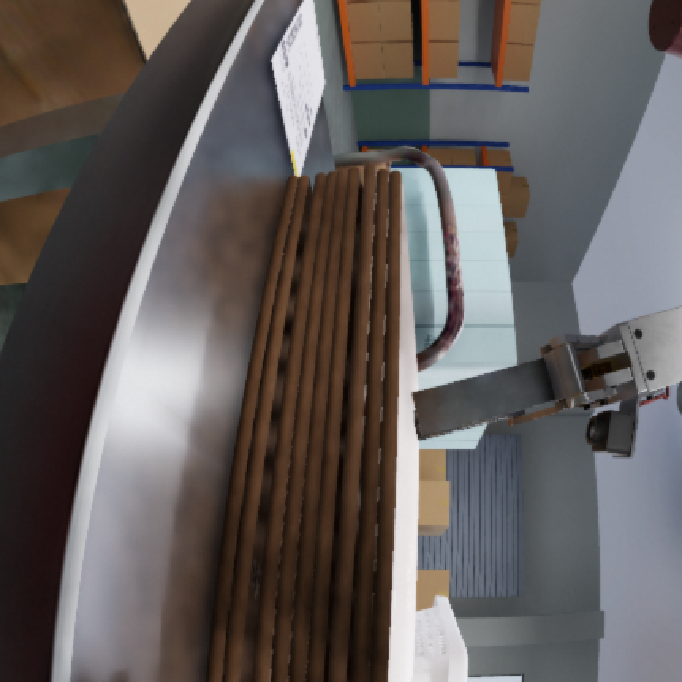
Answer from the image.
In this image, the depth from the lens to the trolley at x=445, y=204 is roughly 92.8 centimeters.
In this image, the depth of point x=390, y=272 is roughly 20.5 centimeters.
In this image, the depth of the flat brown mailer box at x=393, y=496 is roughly 16.3 centimeters.
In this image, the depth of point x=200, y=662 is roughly 14.0 centimeters.
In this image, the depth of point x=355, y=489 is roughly 16.6 centimeters.
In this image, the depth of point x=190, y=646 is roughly 13.5 centimeters.
